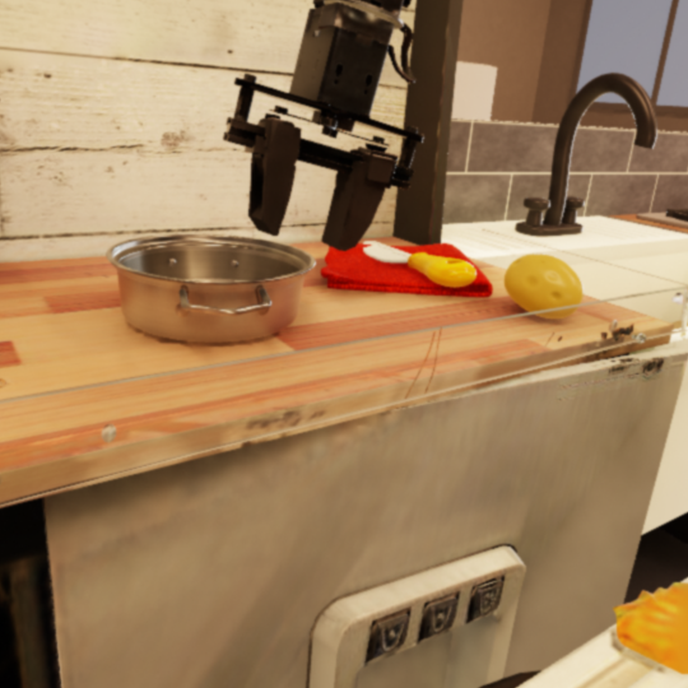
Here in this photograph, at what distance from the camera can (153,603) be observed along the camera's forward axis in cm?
24.9

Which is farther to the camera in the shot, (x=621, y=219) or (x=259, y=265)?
(x=621, y=219)

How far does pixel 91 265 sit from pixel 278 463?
8.48 inches

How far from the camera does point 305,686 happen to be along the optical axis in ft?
0.995

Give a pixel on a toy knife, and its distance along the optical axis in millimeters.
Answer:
[461,272], 378 millimeters

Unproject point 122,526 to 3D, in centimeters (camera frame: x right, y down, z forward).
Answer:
(-7.8, 6.4, 23.2)

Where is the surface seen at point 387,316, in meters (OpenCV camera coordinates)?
(0.023, -0.014, 0.347)

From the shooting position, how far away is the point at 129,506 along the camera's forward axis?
0.230 meters

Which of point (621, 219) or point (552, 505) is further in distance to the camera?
point (621, 219)

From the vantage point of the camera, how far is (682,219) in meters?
0.733

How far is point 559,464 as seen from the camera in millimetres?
333

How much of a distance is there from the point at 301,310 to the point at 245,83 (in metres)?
0.115

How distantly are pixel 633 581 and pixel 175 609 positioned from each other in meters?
0.561

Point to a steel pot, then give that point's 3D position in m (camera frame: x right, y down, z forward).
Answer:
[205,289], at (-0.058, -0.023, 0.274)

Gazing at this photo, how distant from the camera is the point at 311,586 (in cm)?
28.4

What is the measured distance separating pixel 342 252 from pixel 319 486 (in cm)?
21.7

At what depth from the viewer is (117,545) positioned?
0.766ft

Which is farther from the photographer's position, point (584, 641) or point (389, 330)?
point (584, 641)

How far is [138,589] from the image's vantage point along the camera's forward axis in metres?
0.244
